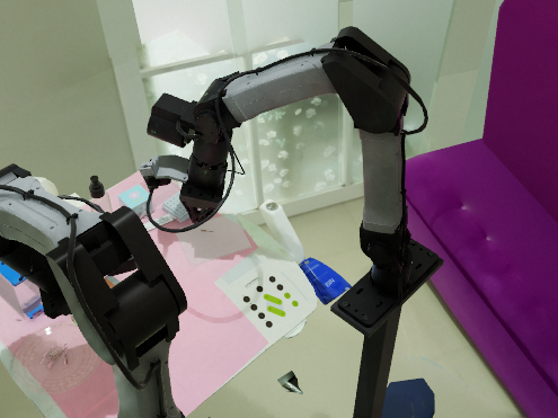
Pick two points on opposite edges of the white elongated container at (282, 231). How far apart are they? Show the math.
Real span ~ 12.7 cm
Opposite edges: (266, 200), (298, 261)
Span in pixels = sqrt((298 - 266)**2 + (261 - 200)**2) = 69 px
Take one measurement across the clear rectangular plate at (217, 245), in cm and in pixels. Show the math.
Real span ~ 11.1 cm
Opposite edges: (182, 249), (242, 229)
Span in pixels = sqrt((242 - 182)**2 + (249 - 229)**2) = 63 px
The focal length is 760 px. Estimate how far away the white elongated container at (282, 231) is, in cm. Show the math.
Distance = focal length * real span / span in pixels = 760 * 12.7 / 69 = 139.9 cm
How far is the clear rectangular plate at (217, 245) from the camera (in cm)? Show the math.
Distance = focal length * real span / span in pixels = 760 * 11.1 / 63 = 133.9 cm
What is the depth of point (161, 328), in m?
0.77
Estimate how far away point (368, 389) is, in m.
1.46
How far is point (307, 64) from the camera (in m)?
1.01
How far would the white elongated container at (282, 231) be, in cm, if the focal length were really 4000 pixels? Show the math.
Distance = focal length * real span / span in pixels = 4000 * 12.7 / 69 = 736.2 cm
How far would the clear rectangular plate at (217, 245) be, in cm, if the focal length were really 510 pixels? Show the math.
Distance = focal length * real span / span in pixels = 510 * 11.1 / 63 = 89.9 cm
